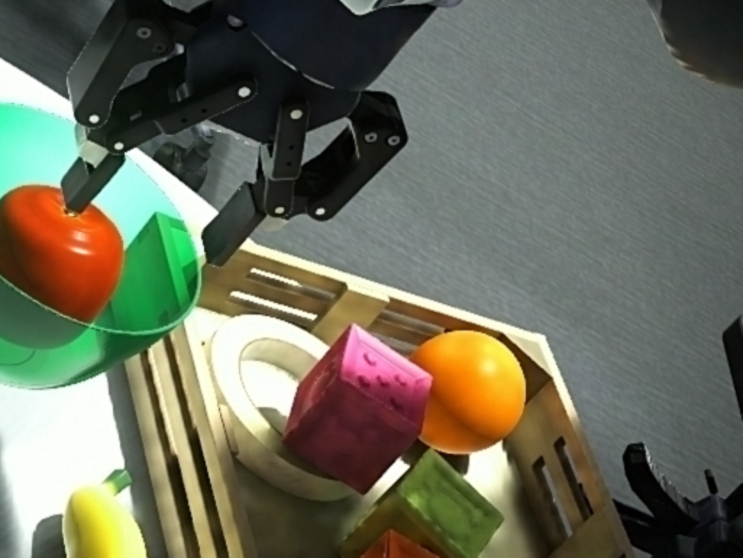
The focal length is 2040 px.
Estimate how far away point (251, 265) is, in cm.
110.8
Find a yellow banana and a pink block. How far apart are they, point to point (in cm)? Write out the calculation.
Yellow banana: pixel (106, 531), depth: about 90.0 cm
Pink block: pixel (381, 390), depth: about 104.3 cm
Difference in the image plane: about 13.8 cm
Depth difference = 104.3 - 90.0 = 14.3 cm
Distance = sqrt(difference in the image plane^2 + depth difference^2) = sqrt(13.8^2 + 14.3^2) = 19.9 cm
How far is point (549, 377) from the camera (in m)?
1.19
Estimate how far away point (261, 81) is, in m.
0.83
